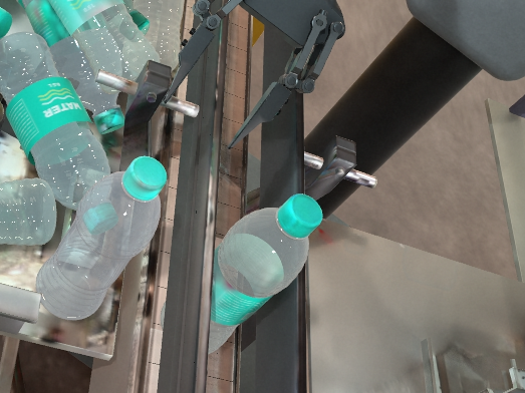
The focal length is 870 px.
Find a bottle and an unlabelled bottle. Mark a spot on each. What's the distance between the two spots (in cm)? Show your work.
Bottle: pixel (267, 264), depth: about 67.3 cm
Unlabelled bottle: pixel (104, 235), depth: about 68.9 cm
Difference in the image plane: about 12.9 cm
Depth difference = 68.9 - 67.3 = 1.6 cm
Distance = sqrt(difference in the image plane^2 + depth difference^2) = sqrt(12.9^2 + 1.6^2) = 13.0 cm
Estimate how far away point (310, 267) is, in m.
1.10
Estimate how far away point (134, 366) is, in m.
0.78
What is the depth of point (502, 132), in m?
1.45
